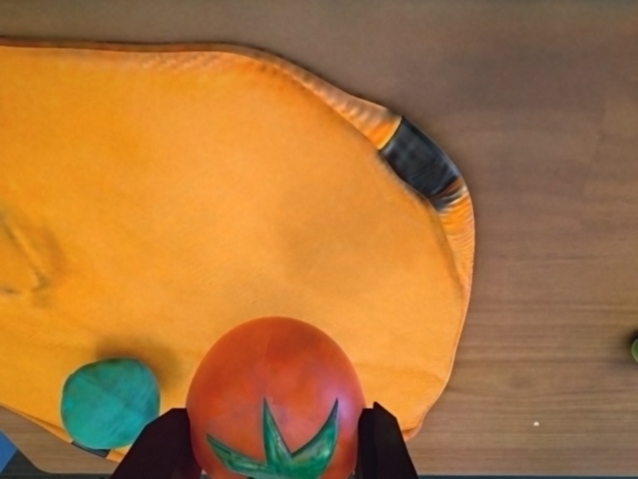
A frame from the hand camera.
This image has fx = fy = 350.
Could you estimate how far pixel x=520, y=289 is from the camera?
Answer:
The depth is 18.8 centimetres.
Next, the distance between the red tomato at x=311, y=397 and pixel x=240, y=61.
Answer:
Roughly 11.6 centimetres.
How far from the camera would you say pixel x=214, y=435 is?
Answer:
The camera is 9.5 centimetres from pixel x=214, y=435.
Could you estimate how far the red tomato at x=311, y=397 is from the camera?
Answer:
Approximately 9.4 centimetres.
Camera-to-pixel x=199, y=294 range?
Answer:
Somewhere near 18.8 centimetres.
